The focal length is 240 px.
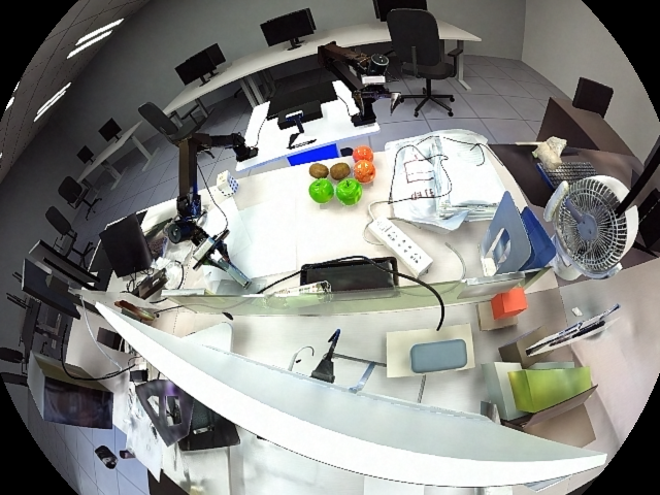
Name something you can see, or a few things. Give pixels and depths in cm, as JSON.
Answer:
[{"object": "green apple", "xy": [321, 193], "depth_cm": 72.9}, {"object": "desk fan", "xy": [589, 212], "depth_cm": 30.9}, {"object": "white paper sheet", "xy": [264, 250], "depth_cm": 75.1}]

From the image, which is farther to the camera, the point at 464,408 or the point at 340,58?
the point at 340,58

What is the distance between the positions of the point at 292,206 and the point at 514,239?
0.664 metres

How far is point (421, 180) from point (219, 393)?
734mm

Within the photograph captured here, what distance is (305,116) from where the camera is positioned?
1074 mm

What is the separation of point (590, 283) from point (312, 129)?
1.256m

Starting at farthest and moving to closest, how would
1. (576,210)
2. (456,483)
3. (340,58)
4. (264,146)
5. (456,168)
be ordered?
(264,146), (340,58), (456,168), (576,210), (456,483)

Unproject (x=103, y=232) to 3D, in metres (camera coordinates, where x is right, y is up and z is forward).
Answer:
(-1.078, 0.071, 0.801)

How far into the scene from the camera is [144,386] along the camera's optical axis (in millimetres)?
423

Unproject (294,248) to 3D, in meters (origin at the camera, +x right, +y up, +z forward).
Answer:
(-0.107, -0.002, 0.726)

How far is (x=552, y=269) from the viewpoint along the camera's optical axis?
0.482 meters

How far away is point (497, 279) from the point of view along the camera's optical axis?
0.364 metres

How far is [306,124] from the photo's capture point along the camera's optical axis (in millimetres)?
1099

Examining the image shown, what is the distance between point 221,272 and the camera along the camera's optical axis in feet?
2.473

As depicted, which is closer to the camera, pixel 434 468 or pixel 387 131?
pixel 434 468

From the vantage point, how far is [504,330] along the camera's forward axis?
0.460 meters

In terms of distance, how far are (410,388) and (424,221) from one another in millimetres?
411

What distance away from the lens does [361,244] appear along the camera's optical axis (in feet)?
2.230
